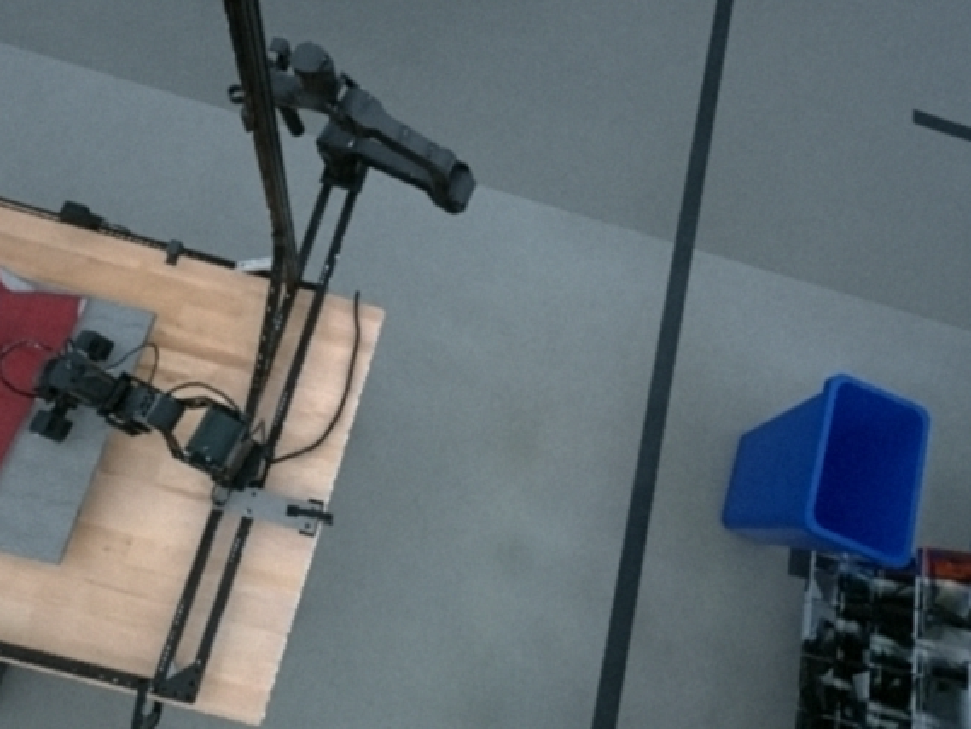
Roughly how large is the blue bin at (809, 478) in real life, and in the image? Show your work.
Real size ≈ 54.8 cm
Edge pixels: (737, 447), (921, 480)
Apparent size = √((921 − 737)² + (480 − 447)²) = 187 px
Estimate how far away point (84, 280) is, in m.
1.405
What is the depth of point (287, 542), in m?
1.303
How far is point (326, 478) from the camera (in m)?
1.346
